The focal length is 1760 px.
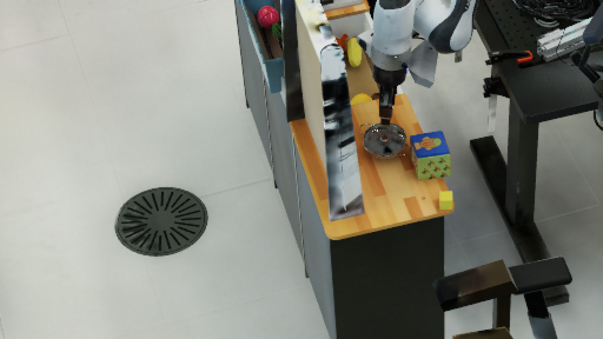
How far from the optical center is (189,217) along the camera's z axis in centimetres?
476.0

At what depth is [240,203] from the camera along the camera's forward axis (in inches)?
188.46

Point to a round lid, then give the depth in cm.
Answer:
(379,146), 404.8 cm

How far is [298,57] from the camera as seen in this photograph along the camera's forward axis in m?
4.035

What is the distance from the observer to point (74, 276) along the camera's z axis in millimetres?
4640

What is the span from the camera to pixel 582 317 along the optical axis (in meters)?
4.440

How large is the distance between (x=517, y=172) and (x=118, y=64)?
1355mm

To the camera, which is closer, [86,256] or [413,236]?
[413,236]

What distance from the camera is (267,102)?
455.9 cm

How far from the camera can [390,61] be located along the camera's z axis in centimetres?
383.5

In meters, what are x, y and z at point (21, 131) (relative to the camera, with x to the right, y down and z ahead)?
(-0.800, -0.109, 5.036)

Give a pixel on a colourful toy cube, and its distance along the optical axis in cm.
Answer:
(430, 145), 397.5 cm

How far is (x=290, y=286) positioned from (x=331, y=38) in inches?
42.39

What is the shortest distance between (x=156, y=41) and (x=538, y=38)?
1.543 m

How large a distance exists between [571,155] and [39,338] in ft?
5.004

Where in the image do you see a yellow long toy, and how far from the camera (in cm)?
[355, 59], 440.0 cm

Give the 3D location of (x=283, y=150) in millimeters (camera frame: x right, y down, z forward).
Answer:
(-46, -49, 4467)

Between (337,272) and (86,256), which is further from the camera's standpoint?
(86,256)

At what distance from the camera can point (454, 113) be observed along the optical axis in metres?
4.978
